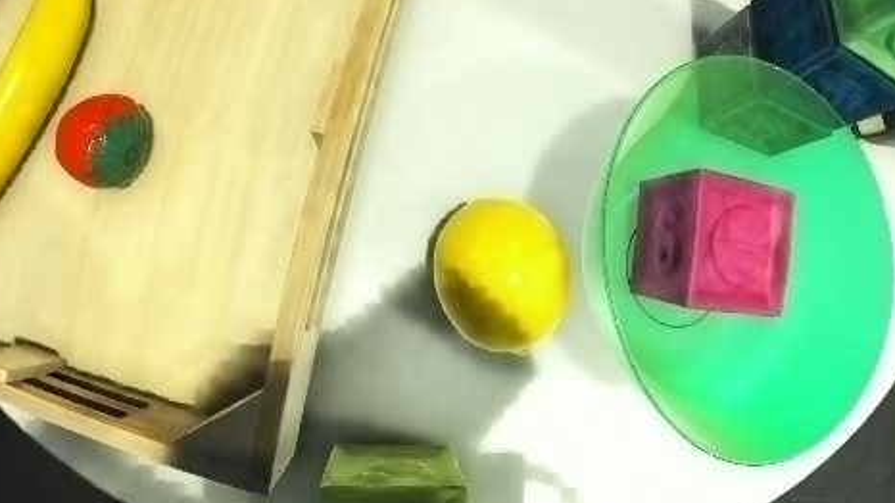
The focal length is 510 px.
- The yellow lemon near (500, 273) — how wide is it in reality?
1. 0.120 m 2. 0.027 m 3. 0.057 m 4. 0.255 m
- 3.
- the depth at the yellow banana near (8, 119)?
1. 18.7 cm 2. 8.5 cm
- 1.
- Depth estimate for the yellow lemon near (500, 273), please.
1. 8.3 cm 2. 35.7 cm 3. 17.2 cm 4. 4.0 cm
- 3.
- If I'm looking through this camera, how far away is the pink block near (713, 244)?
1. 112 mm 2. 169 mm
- 2.
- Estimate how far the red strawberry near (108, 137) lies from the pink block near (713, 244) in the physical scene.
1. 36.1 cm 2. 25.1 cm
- 2.
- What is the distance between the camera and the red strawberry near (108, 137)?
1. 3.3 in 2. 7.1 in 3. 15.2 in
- 2.
